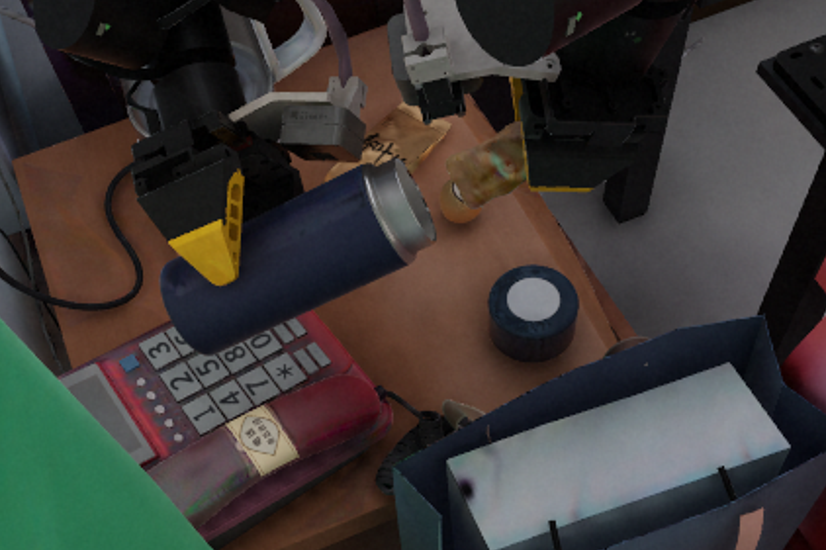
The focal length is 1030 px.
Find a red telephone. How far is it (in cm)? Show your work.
Pixel: (218, 464)
Endpoints: (253, 409), (286, 465)
Apparent span = √((286 - 253)² + (465 - 409)²) = 65 px
Actual span ≈ 4.4 cm
Depth = focal length × actual span / apparent span = 1030 × 4.4 / 65 = 69.7 cm
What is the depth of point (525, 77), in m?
0.49
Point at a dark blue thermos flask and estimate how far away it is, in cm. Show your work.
Pixel: (382, 222)
Endpoints: (172, 321), (422, 196)
Apparent span = √((422 - 172)² + (321 - 196)²) = 280 px
Actual span ≈ 17.1 cm
Depth = focal length × actual span / apparent span = 1030 × 17.1 / 280 = 62.9 cm
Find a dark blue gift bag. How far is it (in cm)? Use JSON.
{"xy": [662, 480], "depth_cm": 58.4}
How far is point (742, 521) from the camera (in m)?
0.57
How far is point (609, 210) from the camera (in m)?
1.36
